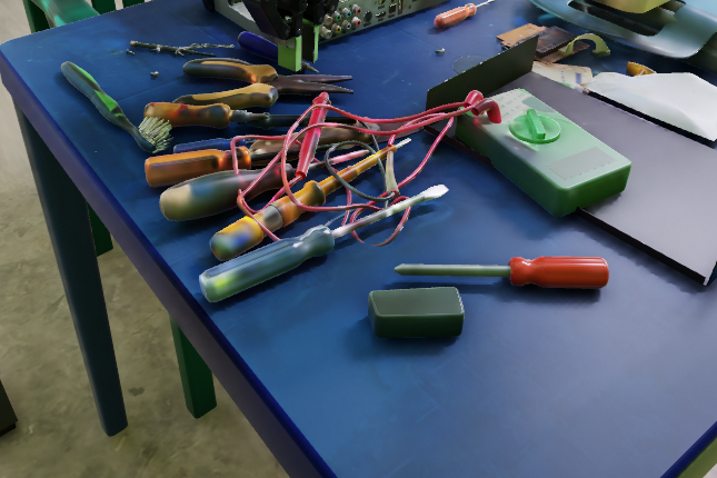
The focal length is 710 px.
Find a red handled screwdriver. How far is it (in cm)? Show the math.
Pixel: (559, 271)
Endpoints: (396, 272), (609, 272)
Size in the image = 609 - 396 = 213 px
True size ≈ 13.5 cm
Depth = focal length · true size / size in the image = 710 · 13.5 / 213 = 45.0 cm
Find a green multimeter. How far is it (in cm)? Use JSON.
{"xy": [563, 179], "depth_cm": 51.1}
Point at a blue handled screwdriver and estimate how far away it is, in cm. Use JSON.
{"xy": [249, 39], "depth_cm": 73.5}
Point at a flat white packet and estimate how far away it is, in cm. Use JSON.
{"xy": [663, 93], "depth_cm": 63.0}
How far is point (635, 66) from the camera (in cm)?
68.7
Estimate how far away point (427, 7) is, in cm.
82.7
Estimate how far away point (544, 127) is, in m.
0.56
